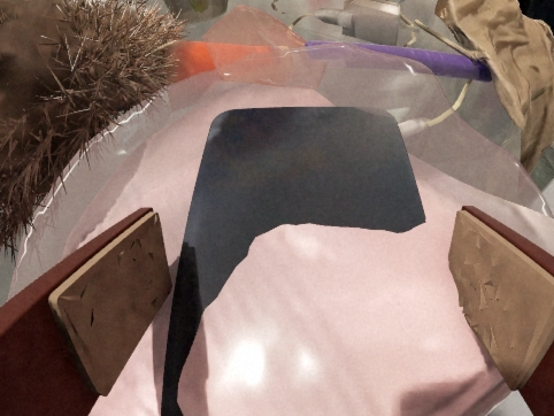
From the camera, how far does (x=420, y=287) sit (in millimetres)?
66

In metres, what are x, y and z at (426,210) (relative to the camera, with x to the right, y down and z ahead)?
(0.045, 0.001, 0.084)

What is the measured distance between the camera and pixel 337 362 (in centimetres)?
5.9

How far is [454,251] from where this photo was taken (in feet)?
0.214

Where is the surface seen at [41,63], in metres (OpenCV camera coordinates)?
(-0.081, -0.049, 0.074)

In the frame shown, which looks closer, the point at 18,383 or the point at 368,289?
the point at 18,383

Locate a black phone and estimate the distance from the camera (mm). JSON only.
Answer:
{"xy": [309, 180], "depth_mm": 91}

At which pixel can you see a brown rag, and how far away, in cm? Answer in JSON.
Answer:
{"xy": [505, 49], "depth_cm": 15.1}

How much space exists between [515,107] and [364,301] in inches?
7.14

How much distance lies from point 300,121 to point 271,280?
61 millimetres

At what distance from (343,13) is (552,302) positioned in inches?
9.43

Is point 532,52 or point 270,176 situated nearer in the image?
point 270,176

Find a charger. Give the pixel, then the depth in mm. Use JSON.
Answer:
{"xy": [364, 23], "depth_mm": 201}

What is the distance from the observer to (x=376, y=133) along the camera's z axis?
0.332 feet

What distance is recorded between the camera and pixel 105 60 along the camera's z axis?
0.344 feet

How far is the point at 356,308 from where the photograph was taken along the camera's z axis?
0.066 meters

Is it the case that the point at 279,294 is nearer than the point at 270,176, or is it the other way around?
the point at 279,294

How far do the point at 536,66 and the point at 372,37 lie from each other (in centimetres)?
12.8

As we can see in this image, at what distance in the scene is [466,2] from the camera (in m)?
0.151

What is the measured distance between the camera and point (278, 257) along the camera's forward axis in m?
0.076
